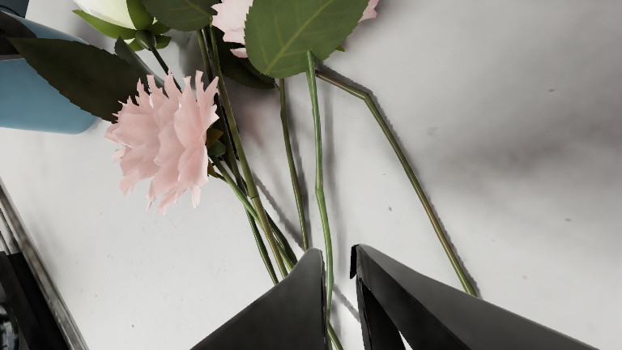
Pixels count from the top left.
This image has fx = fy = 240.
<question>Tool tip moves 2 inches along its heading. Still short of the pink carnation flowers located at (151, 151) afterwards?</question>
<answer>No</answer>
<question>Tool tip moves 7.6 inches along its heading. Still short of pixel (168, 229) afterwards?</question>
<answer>No</answer>
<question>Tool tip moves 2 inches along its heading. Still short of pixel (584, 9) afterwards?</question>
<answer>No</answer>
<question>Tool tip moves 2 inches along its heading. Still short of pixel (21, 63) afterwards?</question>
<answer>Yes</answer>
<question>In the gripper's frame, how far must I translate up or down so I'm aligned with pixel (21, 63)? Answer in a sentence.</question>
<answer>The up/down move of the end effector in its own frame that lines it up with pixel (21, 63) is 3.4 inches up.</answer>
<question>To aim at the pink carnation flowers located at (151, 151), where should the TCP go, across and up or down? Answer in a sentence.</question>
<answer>Centering the claw on the pink carnation flowers located at (151, 151) means moving it 3.2 inches to the left and 1.4 inches up.</answer>
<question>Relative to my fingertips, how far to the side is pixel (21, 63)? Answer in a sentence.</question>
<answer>The left/right gap between the gripper fingers and pixel (21, 63) measures 9.0 inches to the left.</answer>
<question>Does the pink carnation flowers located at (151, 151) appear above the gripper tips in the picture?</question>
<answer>Yes.</answer>
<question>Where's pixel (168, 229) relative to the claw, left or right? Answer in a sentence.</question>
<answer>Compared with the jaws, pixel (168, 229) is off to the left.</answer>
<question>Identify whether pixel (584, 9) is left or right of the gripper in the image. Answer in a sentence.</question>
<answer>Pixel (584, 9) lies to the gripper's right.</answer>
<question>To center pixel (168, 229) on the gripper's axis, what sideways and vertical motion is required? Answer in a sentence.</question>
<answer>The sideways and vertical offset from the gripper's axis to pixel (168, 229) is 5.2 inches to the left and 1.8 inches down.</answer>
